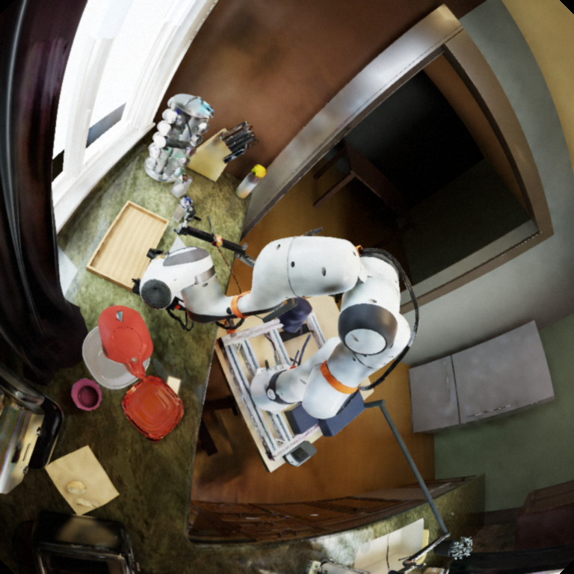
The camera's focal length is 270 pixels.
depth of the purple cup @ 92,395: 53.8 cm
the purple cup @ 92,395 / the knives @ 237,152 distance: 104.8 cm
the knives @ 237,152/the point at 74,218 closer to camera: The point at 74,218
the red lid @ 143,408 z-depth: 62.3 cm
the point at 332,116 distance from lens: 96.0 cm
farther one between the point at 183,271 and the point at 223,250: The point at 223,250
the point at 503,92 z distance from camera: 68.5 cm
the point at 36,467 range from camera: 34.2 cm
